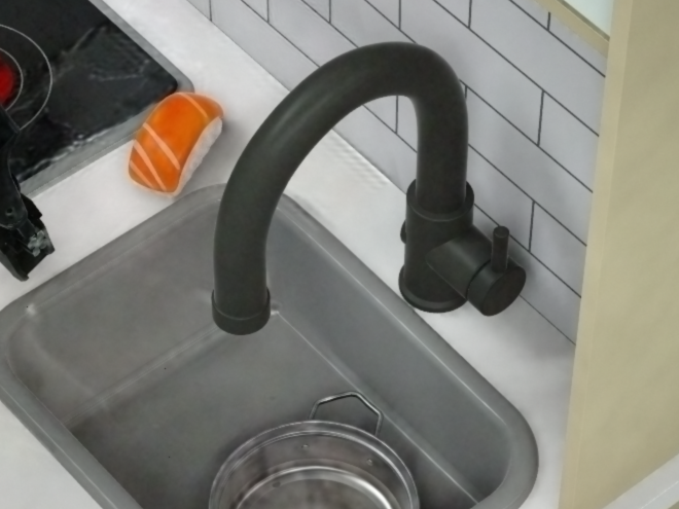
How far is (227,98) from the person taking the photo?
4.686ft

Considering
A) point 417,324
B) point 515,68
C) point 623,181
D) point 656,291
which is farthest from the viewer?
point 417,324

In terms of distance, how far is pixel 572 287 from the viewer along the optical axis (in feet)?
4.260

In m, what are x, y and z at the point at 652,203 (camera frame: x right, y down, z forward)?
(0.125, -0.021, 1.107)

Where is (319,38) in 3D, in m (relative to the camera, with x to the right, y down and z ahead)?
(-0.010, -0.107, 1.375)

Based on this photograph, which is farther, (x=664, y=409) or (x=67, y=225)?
(x=67, y=225)

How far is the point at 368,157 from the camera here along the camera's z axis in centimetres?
139.8

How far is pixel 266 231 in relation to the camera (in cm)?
119.5

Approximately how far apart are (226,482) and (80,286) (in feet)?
0.395

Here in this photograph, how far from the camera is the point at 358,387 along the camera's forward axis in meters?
1.386

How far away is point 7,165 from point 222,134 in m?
0.183

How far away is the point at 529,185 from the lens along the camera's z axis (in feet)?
4.207

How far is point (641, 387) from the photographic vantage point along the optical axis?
120.9 centimetres

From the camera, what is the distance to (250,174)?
1.174 metres

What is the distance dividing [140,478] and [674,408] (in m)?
0.272

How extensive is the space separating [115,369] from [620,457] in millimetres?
277

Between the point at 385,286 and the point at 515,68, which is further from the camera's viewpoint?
the point at 385,286

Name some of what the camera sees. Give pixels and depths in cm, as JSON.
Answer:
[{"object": "silver metal pot", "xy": [354, 482], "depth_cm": 134.9}, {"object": "tap lever", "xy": [496, 288], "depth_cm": 128.8}, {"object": "orange salmon sushi toy", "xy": [183, 115], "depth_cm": 138.1}]
